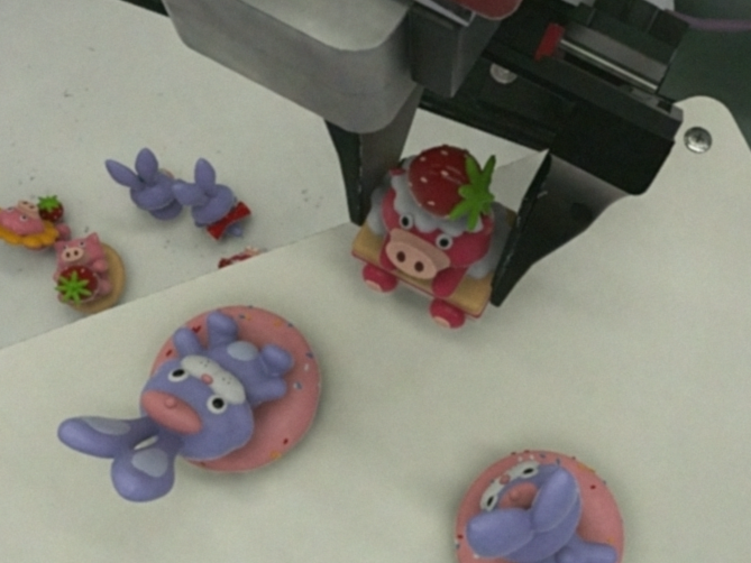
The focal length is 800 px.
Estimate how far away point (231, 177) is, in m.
0.705
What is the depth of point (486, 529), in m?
0.228
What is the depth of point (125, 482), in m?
0.222
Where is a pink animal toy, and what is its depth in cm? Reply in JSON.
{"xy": [39, 227], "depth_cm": 64.5}
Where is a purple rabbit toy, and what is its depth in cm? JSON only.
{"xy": [212, 391], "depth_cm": 26.5}
